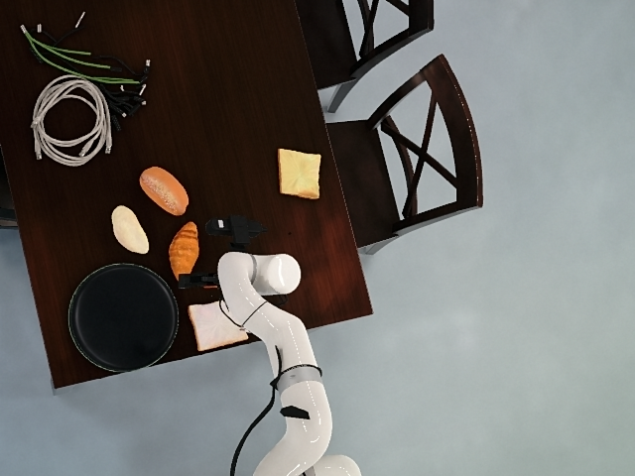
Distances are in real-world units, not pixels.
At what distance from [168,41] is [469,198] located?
85.1 centimetres

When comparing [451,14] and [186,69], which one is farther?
[451,14]

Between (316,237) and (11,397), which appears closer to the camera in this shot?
(316,237)

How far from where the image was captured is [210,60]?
10.855 ft

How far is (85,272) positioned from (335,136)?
903mm

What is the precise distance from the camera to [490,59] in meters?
4.308

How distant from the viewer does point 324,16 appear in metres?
3.763

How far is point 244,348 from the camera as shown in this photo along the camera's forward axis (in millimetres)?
3967

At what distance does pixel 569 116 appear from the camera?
433.5 cm

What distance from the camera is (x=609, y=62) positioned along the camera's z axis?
4401 millimetres

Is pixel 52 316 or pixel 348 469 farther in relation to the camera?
pixel 52 316

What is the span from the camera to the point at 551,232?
425.0cm

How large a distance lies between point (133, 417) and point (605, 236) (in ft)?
5.355

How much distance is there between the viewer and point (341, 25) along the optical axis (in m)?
3.770

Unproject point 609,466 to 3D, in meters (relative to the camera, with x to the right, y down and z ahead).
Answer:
(0.924, 0.723, 4.156)

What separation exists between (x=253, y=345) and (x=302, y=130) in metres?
0.893

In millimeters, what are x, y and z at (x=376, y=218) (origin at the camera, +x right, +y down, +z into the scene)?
(166, -54, 3692)

